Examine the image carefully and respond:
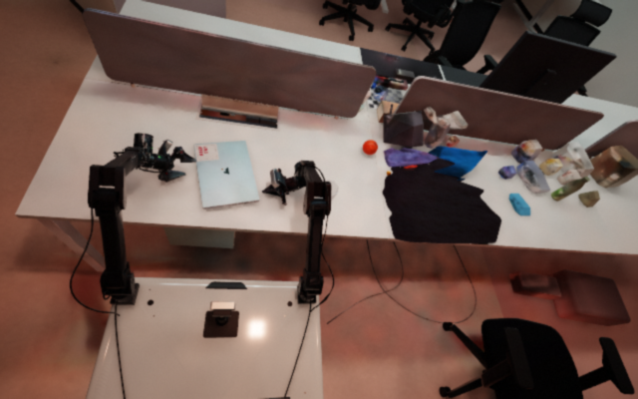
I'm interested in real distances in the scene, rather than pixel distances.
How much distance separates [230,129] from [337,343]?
134.3 centimetres

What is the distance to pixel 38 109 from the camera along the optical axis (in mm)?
2100

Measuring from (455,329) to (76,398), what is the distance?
2.043m

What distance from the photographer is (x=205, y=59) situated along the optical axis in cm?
134.0

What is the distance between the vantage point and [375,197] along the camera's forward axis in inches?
58.11

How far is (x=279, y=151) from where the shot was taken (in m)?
1.473

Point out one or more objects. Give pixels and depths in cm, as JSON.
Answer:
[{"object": "silver laptop", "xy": [217, 165], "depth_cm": 132.3}, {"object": "chair", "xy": [543, 355], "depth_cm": 163.1}, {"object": "black faceted container", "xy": [400, 126], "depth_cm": 159.2}]

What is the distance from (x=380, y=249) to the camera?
2204 mm

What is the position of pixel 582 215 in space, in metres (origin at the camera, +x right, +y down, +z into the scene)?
(1.525, 0.095, 1.780)

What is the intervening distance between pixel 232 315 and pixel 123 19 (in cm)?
118.8

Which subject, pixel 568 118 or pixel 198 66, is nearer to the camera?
pixel 198 66

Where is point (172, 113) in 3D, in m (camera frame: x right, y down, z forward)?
(-0.679, -0.401, 1.431)

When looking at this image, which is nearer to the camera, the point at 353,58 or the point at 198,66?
the point at 198,66

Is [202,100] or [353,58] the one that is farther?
[353,58]

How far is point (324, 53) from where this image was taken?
6.422 feet

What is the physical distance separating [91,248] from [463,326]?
2237 mm

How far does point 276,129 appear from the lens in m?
1.537

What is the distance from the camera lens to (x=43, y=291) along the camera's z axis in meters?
1.589
